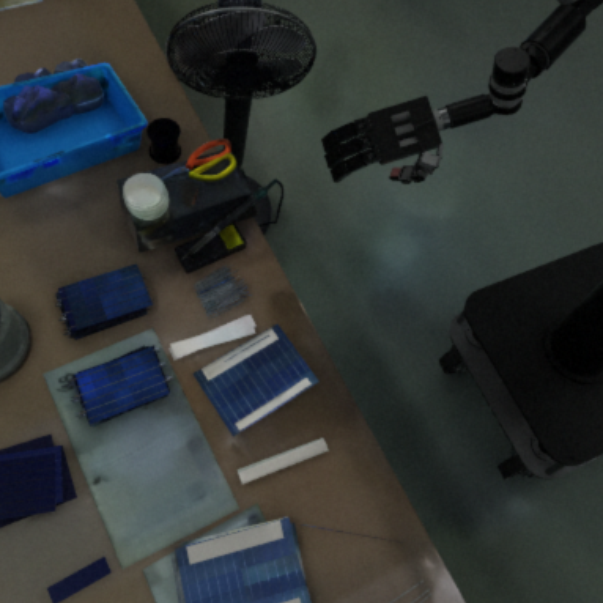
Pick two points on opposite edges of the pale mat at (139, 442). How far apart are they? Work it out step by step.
Real size ≈ 40.6 cm
Edges: (101, 349), (180, 539)
Apparent size = √((180 - 101)² + (539 - 349)²) = 206 px
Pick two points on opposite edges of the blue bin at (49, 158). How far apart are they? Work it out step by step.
Real size ≈ 24.1 cm
Edges: (37, 77), (72, 172)
Apparent size = √((72 - 37)² + (172 - 77)²) = 101 px
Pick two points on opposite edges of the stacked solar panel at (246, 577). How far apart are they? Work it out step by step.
Real size ≈ 20.8 cm
Edges: (184, 595), (299, 563)
Apparent size = √((299 - 184)² + (595 - 563)²) = 119 px
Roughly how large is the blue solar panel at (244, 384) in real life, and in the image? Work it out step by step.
Real size ≈ 21.0 cm
Edges: (212, 405), (297, 351)
Apparent size = √((297 - 212)² + (405 - 351)²) = 101 px
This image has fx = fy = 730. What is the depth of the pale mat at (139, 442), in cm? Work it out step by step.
Distance = focal length · real size / apparent size = 730 · 40.6 / 206 = 143.9 cm
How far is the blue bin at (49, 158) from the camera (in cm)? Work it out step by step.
Distance = focal length · real size / apparent size = 730 · 24.1 / 101 = 174.2 cm
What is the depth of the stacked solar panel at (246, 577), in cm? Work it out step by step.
Distance = focal length · real size / apparent size = 730 · 20.8 / 119 = 127.6 cm
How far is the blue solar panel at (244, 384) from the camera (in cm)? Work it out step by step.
Distance = focal length · real size / apparent size = 730 · 21.0 / 101 = 151.8 cm
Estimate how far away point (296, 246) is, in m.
2.547
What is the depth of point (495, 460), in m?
2.238
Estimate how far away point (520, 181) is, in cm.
280.7
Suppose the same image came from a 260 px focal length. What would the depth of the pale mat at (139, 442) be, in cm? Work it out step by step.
Distance = focal length · real size / apparent size = 260 · 40.6 / 206 = 51.2 cm
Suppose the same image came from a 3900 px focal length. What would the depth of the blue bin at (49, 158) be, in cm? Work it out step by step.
Distance = focal length · real size / apparent size = 3900 · 24.1 / 101 = 930.6 cm
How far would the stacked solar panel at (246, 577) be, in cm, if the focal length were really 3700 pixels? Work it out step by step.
Distance = focal length · real size / apparent size = 3700 · 20.8 / 119 = 646.7 cm
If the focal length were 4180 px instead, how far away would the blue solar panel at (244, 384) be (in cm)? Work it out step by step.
Distance = focal length · real size / apparent size = 4180 · 21.0 / 101 = 869.1 cm
